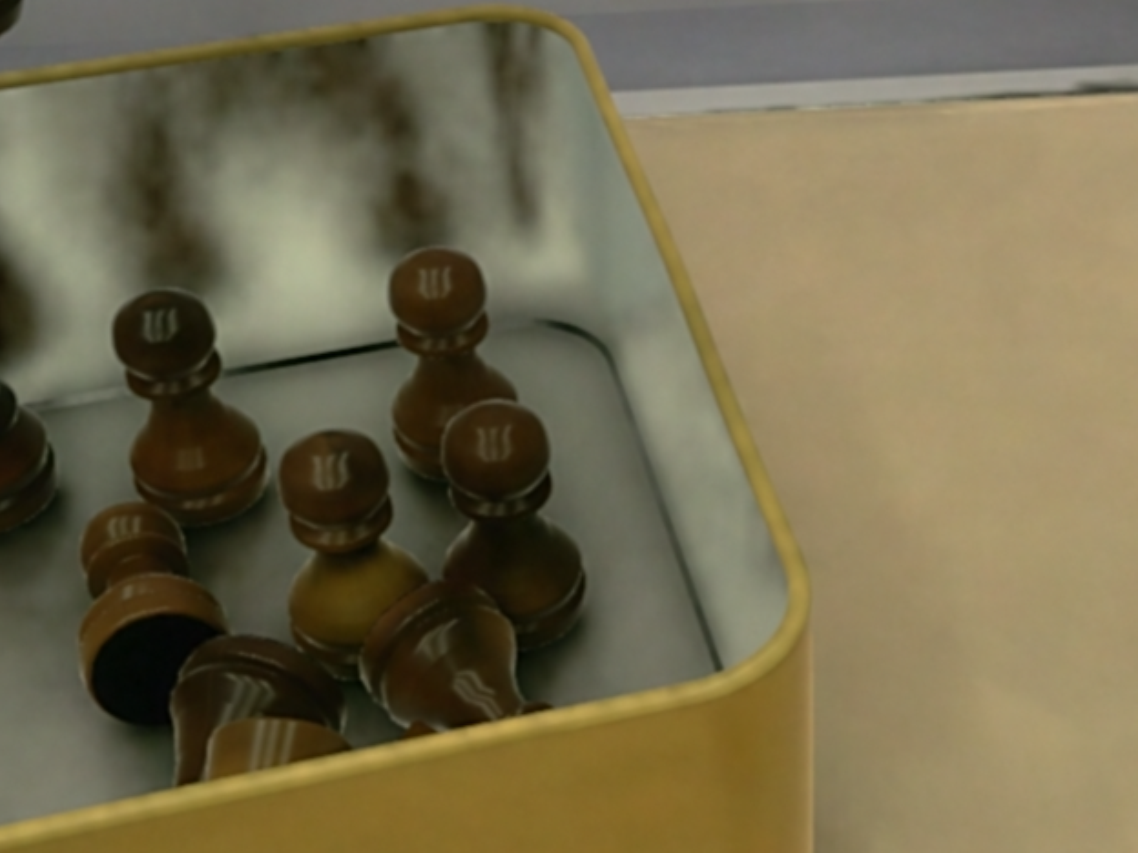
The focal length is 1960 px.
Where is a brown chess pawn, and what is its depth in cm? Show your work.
Location: (212, 471)
Endpoints: (137, 293), (219, 521)
Size in pixels = √((219 − 137)² + (521 − 293)²) = 242 px
True size ≈ 2.9 cm
Distance from the camera = focal length × true size / size in pixels = 1960 × 2.9 / 242 = 23.5 cm
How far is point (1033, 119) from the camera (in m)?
0.31
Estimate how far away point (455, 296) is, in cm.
22.6
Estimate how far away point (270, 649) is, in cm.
19.8
